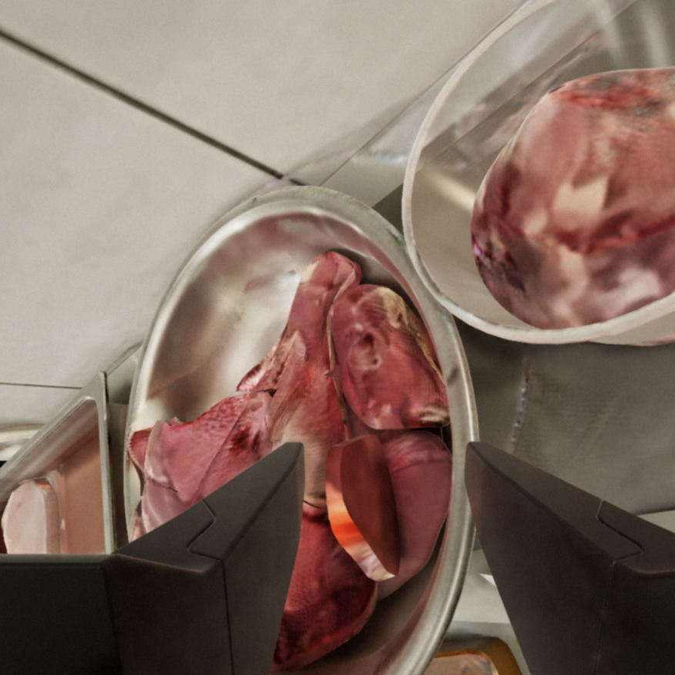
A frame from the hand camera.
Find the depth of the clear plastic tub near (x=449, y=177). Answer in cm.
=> 25.1 centimeters
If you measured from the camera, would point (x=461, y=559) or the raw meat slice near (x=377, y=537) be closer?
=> Point (x=461, y=559)
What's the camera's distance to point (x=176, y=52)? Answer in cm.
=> 25.7 centimeters
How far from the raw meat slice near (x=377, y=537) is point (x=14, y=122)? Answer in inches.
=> 12.4 inches
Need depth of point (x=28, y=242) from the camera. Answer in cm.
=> 36.0 centimeters
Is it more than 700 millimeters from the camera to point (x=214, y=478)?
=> No
